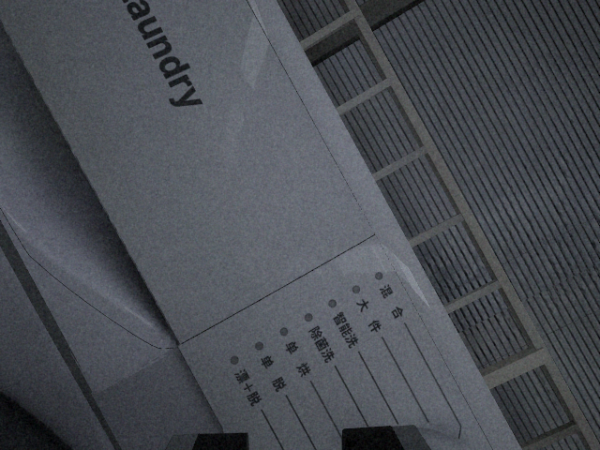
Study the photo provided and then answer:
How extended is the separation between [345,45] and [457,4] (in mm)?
357

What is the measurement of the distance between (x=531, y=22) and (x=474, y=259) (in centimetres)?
73.0

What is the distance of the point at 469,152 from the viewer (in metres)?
1.251

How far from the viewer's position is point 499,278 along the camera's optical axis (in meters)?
1.049

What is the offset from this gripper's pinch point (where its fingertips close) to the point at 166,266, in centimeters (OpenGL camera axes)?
(-4.8, 3.4, -6.5)

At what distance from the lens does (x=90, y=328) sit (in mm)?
151

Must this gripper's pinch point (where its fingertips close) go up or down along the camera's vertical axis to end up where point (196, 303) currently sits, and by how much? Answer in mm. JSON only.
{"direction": "up", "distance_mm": 20}

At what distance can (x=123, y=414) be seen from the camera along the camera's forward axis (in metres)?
0.151

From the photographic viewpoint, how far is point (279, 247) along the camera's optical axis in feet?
0.505

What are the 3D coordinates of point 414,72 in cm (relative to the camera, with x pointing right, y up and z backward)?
(35.6, 47.2, -125.7)

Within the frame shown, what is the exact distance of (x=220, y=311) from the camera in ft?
0.494

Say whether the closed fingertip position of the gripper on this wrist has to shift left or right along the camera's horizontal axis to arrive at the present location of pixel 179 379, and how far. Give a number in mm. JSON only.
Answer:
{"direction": "left", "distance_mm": 44}

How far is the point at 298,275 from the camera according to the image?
154 mm

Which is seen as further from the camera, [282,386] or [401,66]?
[401,66]

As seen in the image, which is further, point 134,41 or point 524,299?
point 524,299

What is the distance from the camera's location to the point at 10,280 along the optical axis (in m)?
0.152

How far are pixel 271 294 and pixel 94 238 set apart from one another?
0.081 metres

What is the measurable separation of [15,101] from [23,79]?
0.015m

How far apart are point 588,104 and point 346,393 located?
1.417m

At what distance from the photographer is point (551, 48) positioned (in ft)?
3.986

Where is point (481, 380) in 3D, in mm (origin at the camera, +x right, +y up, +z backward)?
(74, -64, -166)

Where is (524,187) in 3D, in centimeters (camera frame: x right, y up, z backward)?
(68.7, 11.3, -124.0)

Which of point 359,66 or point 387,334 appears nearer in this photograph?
point 387,334

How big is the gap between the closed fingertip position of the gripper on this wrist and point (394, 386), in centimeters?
8.2

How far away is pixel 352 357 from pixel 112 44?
0.488 ft
